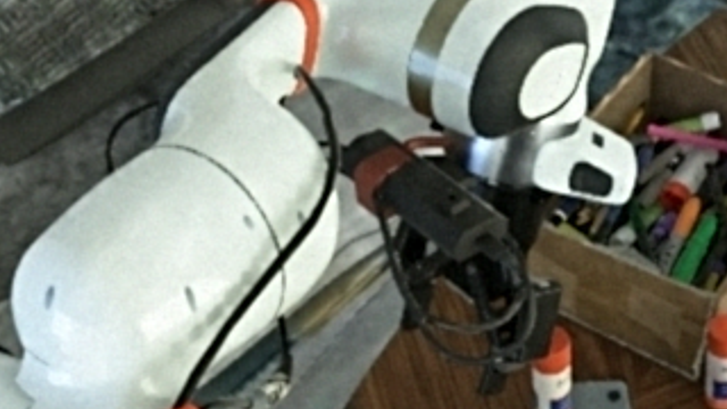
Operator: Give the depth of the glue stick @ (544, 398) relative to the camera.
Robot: 1.21 m
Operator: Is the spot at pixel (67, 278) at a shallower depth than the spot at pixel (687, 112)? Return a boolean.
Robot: true
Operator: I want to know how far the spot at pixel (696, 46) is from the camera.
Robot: 1.65 m
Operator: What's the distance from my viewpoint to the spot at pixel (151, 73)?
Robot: 2.40 m
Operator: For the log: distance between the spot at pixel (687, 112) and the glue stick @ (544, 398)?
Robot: 0.42 m
